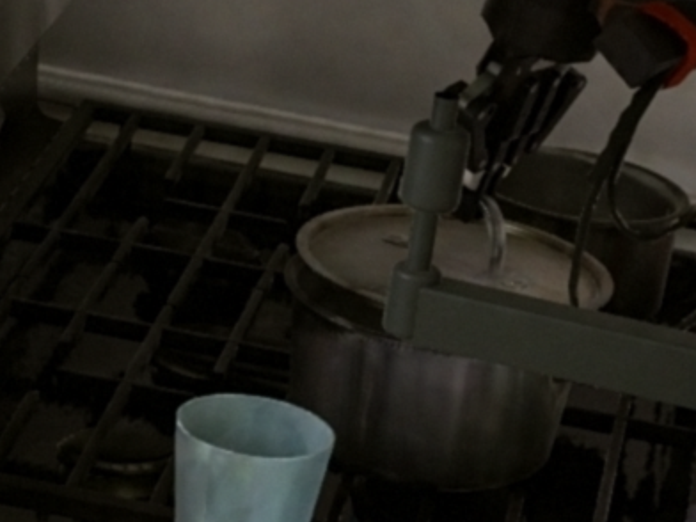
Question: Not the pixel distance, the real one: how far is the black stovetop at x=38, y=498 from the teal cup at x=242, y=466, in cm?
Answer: 19

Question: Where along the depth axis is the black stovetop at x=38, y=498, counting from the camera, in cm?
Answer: 218

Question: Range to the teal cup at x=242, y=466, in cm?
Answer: 204

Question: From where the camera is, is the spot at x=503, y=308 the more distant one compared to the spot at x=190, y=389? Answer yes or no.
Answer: no

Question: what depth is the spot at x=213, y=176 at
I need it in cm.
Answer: 289

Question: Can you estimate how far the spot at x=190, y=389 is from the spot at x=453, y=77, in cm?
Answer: 51

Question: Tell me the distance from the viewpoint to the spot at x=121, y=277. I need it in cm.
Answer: 272

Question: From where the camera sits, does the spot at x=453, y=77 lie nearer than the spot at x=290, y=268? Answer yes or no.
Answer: no

